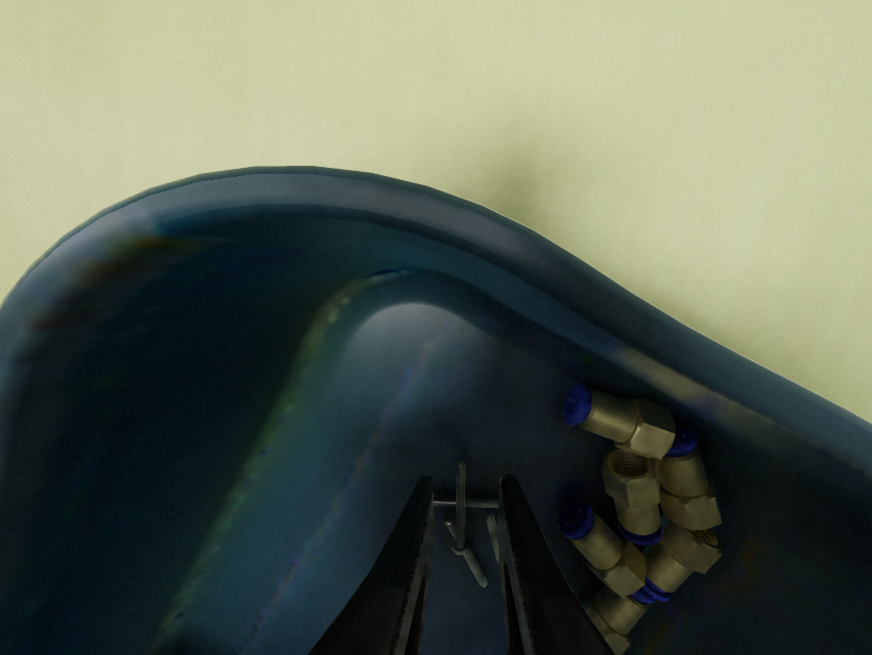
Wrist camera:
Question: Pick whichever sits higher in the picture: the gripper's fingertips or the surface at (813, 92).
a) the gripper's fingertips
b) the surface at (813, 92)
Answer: b

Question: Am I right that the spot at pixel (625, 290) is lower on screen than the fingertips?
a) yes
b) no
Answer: b

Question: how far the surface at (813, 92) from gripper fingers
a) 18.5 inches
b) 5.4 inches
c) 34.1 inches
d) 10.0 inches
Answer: b

